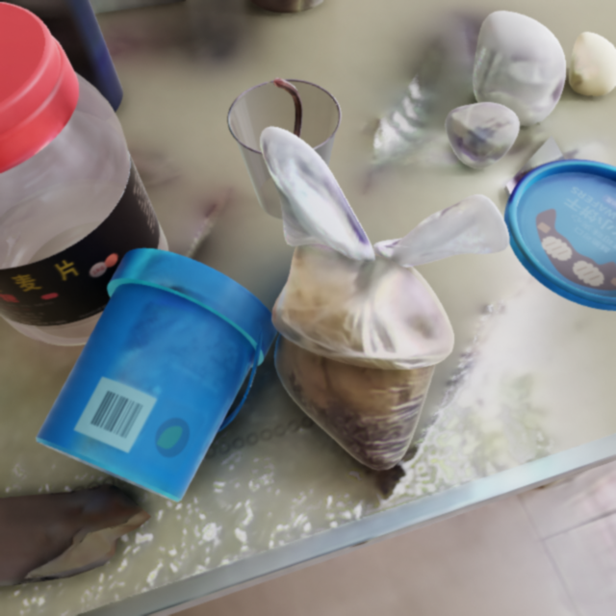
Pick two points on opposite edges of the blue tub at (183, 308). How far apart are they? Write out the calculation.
Physical span ≈ 12.6 cm
Edge pixels: (113, 476), (211, 268)
Apparent span = √((211 - 113)² + (476 - 268)²) = 230 px
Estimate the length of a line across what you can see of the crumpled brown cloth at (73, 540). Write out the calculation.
Physical span ≈ 5.2 cm
Edge pixels: (67, 491), (78, 574)
Apparent span = √((78 - 67)² + (574 - 491)²) = 84 px
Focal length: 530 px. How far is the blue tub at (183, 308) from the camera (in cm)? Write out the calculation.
Depth = focal length · physical span / apparent span = 530 · 12.6 / 230 = 29.0 cm
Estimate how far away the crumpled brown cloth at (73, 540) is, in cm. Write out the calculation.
Depth = focal length · physical span / apparent span = 530 · 5.2 / 84 = 32.8 cm
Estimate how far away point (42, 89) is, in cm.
27.0
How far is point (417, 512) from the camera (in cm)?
34.7
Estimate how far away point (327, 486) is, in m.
0.355
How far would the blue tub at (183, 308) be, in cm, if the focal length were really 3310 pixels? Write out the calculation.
Depth = focal length · physical span / apparent span = 3310 · 12.6 / 230 = 181.3 cm
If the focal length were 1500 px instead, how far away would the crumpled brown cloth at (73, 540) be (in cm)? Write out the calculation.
Depth = focal length · physical span / apparent span = 1500 · 5.2 / 84 = 92.9 cm
